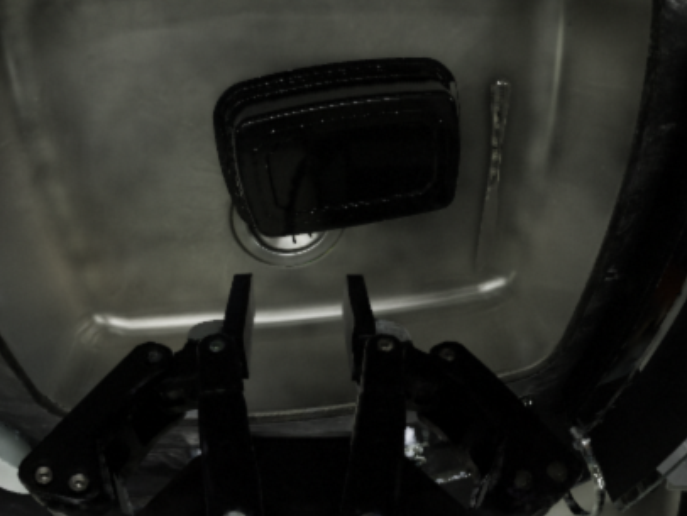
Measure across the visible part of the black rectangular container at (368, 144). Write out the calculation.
True span: about 14.1 cm
Edges: (328, 63), (353, 226)
Apparent span = sqrt((353 - 328)^2 + (226 - 63)^2) = 165 px
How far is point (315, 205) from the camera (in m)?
0.334
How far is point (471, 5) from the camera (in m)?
0.294
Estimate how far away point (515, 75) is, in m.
0.328
